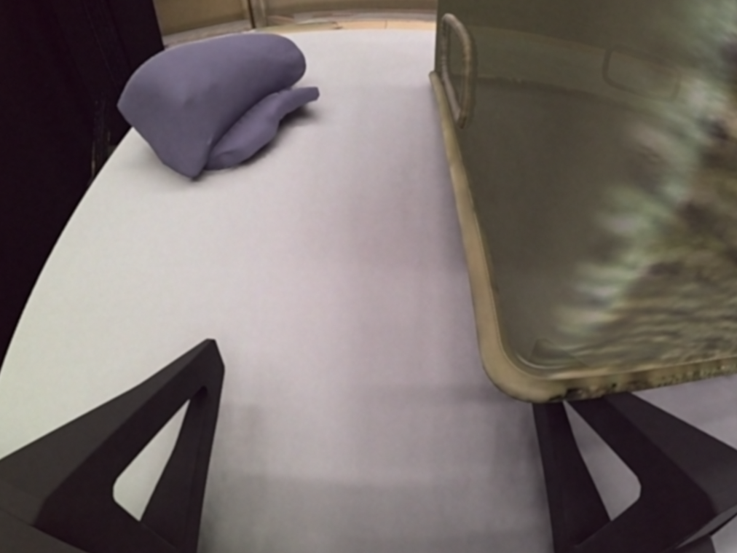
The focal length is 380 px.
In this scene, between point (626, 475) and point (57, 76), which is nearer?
point (626, 475)

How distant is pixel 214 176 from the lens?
195 millimetres

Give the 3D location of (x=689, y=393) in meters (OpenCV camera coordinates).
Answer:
(0.137, 0.050, 0.116)

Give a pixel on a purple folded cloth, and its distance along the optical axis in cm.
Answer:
[177, 90], 16.1 cm

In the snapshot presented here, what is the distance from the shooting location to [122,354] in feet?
0.439

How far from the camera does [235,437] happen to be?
11.7 cm

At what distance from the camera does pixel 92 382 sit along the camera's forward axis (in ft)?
0.413

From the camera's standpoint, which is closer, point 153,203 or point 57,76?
point 153,203

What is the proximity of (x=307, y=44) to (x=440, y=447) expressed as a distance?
344 millimetres

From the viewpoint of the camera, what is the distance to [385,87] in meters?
0.247

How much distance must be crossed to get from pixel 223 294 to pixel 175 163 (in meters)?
0.094

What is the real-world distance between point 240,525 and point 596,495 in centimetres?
10.9

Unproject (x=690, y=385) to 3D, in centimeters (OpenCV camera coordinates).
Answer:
(14.0, 4.7, 11.8)

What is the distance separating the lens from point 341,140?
0.209 meters

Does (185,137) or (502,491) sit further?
(185,137)

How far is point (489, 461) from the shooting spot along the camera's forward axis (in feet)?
0.363

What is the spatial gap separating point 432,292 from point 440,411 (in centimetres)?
4.8

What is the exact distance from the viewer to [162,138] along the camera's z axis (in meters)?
0.183
